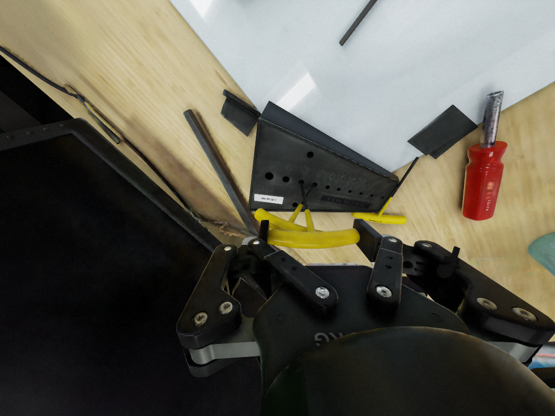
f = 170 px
the spot at pixel 473,50 camera depth:
6.3 inches
d(the red screwdriver seen at 479,207, the spot at pixel 508,354):
10.7 inches
range to the yellow wrench seen at 351,234:
5.7 inches
the spot at pixel 512,26 distance from lens:
5.9 inches
the black tool holder seen at 353,174 camera range:
8.7 inches
the red screwdriver seen at 479,207 range from camera:
8.4 inches
nearest pick (the spot at pixel 491,338, the spot at pixel 378,6):
the spot at pixel 491,338
the spot at pixel 219,49 depth from viewpoint:
7.7 inches
